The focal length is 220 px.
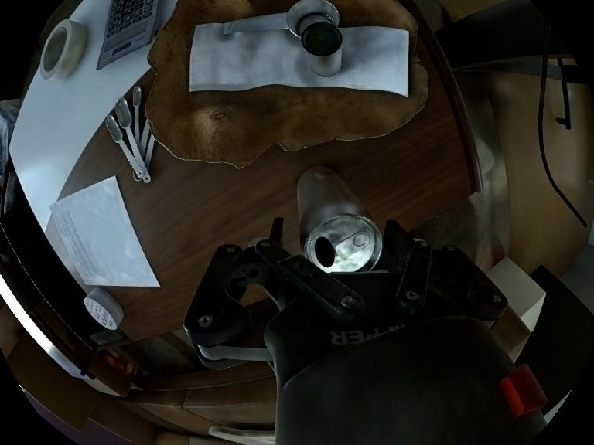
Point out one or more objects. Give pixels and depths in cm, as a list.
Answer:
- white paper sheet [106, 248]: 31.5 cm
- grey calculator [141, 27]: 15.7 cm

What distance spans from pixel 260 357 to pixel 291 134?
0.197 meters

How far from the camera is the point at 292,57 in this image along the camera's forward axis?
0.642 feet

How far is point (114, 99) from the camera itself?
8.35 inches

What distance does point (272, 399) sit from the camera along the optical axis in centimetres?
58.6

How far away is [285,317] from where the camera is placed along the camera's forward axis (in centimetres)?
7.3

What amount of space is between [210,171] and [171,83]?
0.124 m

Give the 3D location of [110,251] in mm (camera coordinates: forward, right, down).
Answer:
(318, -357, 56)

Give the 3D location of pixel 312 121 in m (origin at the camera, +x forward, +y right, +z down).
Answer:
(0.214, 0.016, -0.105)

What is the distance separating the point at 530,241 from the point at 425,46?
149.5 cm

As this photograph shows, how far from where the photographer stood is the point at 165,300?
0.366 meters

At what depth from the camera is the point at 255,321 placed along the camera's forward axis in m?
0.951

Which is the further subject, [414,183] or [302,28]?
[414,183]

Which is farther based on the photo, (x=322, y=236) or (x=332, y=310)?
(x=322, y=236)

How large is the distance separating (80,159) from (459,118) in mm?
609

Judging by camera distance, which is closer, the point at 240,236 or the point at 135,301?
the point at 240,236

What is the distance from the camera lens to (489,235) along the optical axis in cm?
78.5

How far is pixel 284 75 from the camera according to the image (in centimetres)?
20.3
